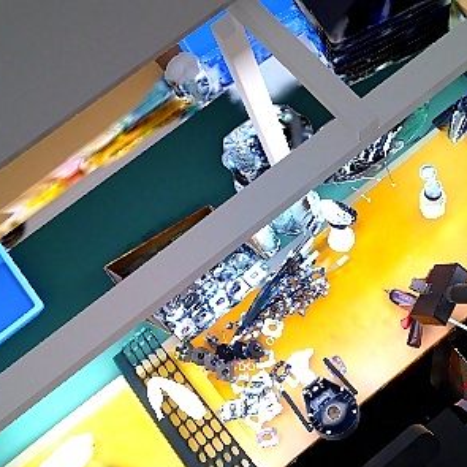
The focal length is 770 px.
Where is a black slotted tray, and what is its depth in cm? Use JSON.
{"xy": [192, 461], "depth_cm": 183.3}
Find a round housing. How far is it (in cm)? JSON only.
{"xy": [322, 404], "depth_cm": 182.7}
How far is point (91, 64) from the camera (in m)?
1.23
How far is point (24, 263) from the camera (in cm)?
213.1
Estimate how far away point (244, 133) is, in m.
2.15
